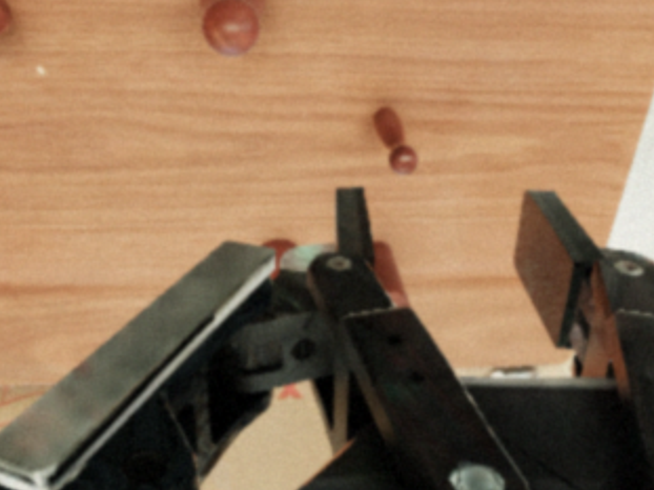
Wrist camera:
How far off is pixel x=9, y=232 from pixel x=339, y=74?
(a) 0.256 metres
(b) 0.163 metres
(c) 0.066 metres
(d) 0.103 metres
(a)
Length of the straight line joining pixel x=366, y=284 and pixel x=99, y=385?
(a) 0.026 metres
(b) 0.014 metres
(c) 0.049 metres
(c)
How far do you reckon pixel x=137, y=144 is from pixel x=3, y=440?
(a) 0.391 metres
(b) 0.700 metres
(a)
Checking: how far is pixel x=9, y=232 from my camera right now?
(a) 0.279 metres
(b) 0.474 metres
(b)
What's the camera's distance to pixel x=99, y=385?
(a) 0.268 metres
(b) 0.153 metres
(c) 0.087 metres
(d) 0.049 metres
(c)
